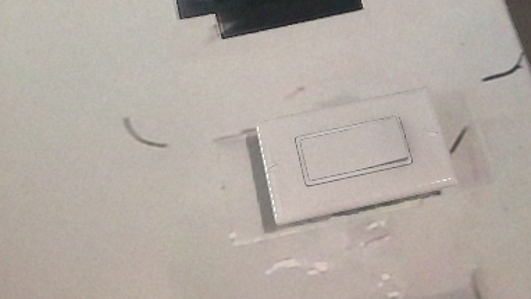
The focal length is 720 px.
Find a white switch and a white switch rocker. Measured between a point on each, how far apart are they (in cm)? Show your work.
White switch: at (299, 202), depth: about 41.9 cm
White switch rocker: at (362, 139), depth: about 43.2 cm
Difference in the image plane: about 5.2 cm
Depth difference = 43.2 - 41.9 = 1.3 cm
Distance = sqrt(difference in the image plane^2 + depth difference^2) = sqrt(5.2^2 + 1.3^2) = 5.4 cm
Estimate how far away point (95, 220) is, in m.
0.445
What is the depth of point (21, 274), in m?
0.431
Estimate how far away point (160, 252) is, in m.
0.436
